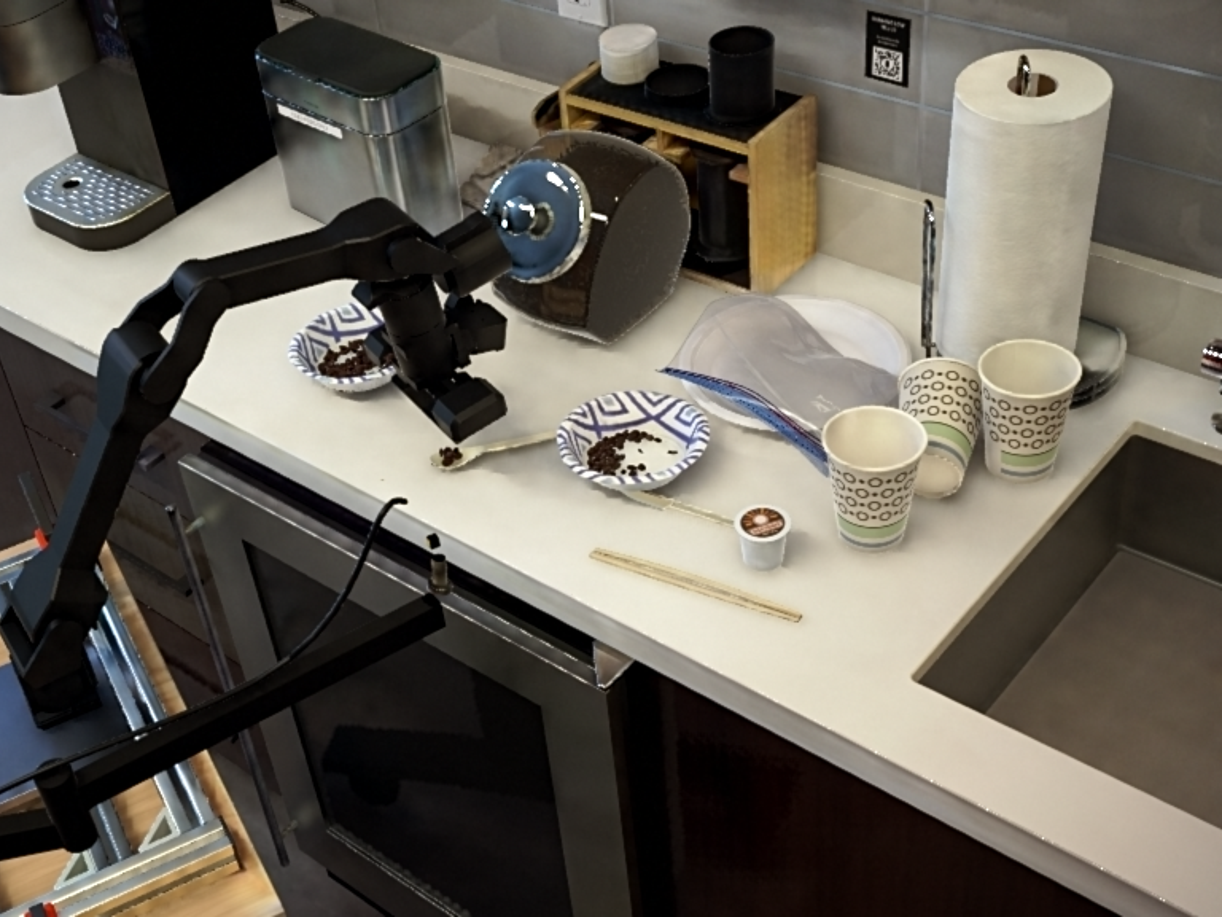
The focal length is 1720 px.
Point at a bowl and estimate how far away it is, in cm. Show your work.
Location: (599, 421)
Edges: (556, 440), (708, 440)
Size in the image = 708 − 556 = 152 px
True size ≈ 14.9 cm
Distance = focal length × true size / size in the image = 1720 × 14.9 / 152 = 168.6 cm
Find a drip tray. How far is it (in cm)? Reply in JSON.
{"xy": [67, 209], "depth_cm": 221.6}
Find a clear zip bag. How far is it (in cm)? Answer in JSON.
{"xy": [791, 386], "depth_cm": 165.0}
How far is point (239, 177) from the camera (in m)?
2.289
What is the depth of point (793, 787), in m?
1.534
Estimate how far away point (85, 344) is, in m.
2.041
